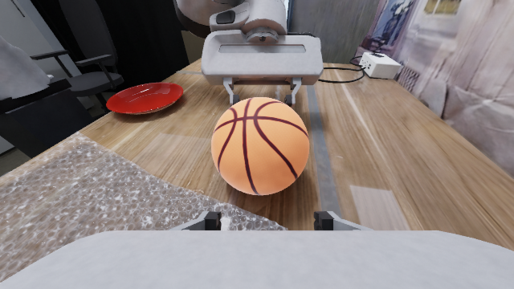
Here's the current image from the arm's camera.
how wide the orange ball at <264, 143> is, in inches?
About 4.0 in across.

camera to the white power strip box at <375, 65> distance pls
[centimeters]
Approximately 50.5 cm.

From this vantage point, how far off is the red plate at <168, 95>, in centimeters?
I'd say 43.0 cm.

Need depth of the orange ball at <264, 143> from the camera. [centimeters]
It's 14.2 cm away.

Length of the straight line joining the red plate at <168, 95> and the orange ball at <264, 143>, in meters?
My estimate is 0.400 m.

